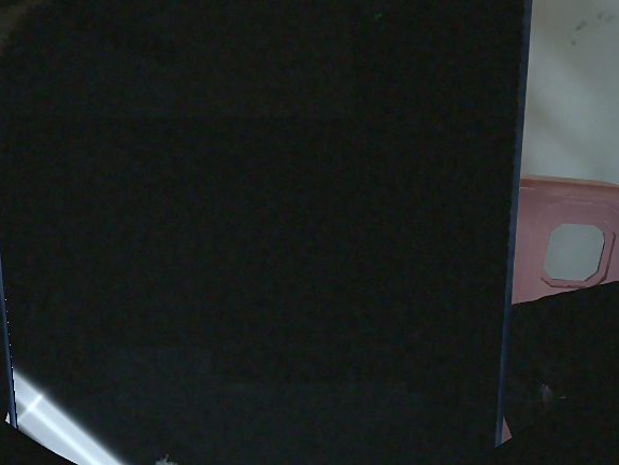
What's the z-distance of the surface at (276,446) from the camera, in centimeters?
9.0 centimeters
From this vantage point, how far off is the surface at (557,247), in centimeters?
18.6 centimeters
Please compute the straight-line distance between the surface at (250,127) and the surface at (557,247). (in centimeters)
13.2 centimeters
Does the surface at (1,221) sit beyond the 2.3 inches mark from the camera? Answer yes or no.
Yes
